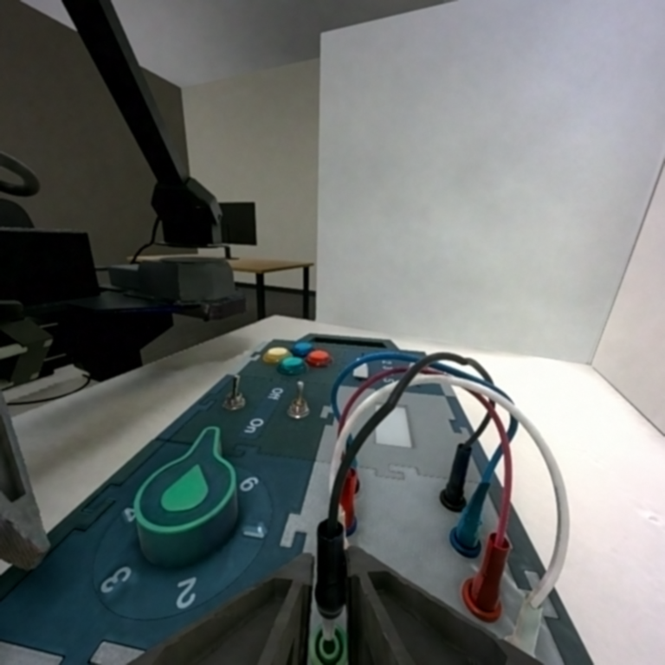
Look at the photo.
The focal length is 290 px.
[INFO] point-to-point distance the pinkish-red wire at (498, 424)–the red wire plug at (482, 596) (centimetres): 6.3
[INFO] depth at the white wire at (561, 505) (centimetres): 8.3
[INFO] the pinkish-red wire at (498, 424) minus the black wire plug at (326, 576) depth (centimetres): 3.1
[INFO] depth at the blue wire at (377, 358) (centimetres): 11.9
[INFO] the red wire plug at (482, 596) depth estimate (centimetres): 10.6
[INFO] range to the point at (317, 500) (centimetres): 15.3
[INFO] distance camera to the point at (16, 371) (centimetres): 15.1
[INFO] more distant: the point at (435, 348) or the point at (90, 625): point at (435, 348)
